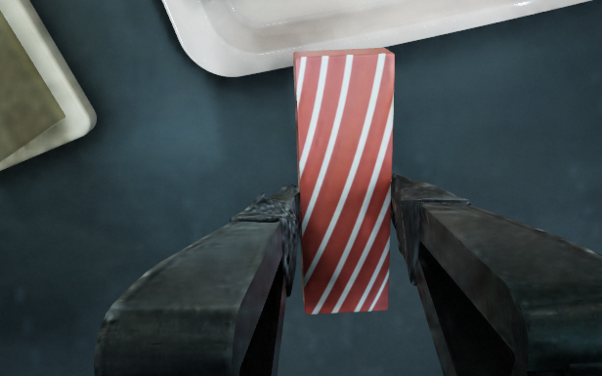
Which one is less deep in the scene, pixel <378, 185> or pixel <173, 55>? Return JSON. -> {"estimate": "pixel <378, 185>"}
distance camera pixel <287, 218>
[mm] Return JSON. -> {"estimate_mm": 123}
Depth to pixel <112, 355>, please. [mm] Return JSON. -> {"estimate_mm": 73}
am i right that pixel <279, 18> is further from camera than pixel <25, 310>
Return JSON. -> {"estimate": false}
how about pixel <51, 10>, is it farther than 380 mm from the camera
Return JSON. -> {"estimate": false}
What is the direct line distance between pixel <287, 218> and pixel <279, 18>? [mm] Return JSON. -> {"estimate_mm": 89}
